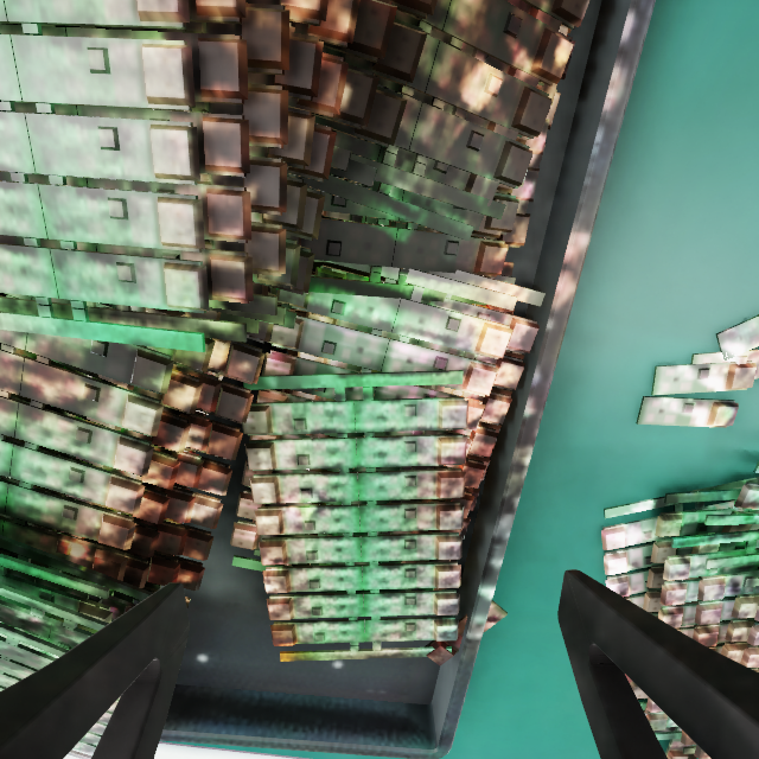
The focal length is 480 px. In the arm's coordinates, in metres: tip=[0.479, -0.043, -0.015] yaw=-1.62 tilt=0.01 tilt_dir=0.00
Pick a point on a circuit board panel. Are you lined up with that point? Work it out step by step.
Circuit board panel: at (299, 453)
Where the gripper would land: (372, 493)
Gap right in the image: about -0.022 m
Gap up in the image: about 0.014 m
Image right, in the arm's axes = (cos(yaw), sin(yaw)) = (cos(-1.62), sin(-1.62)) = (-0.049, -0.999)
Image up, in the arm's axes = (-sin(yaw), cos(yaw)) = (0.999, -0.049)
Move = gap right * image right + gap up * image up = -0.022 * (-0.049, -0.999) + 0.014 * (0.999, -0.049) = (0.015, 0.021) m
Goal = tip + move = (0.479, -0.043) + (0.015, 0.021) = (0.494, -0.022) m
Length of the move = sqrt(0.015^2 + 0.021^2) = 0.026 m
Lined up (within 0.02 m)? 0.026 >= 0.02, so no
